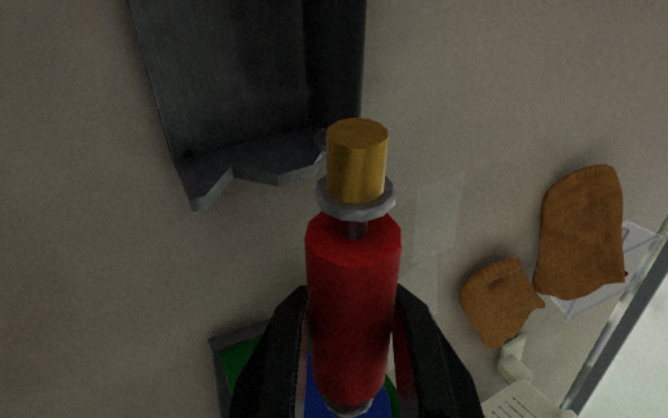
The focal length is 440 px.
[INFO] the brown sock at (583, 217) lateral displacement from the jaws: 23.1 centimeters to the right
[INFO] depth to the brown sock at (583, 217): 41.9 centimeters
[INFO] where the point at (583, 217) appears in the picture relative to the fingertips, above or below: above
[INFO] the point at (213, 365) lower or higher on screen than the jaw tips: lower
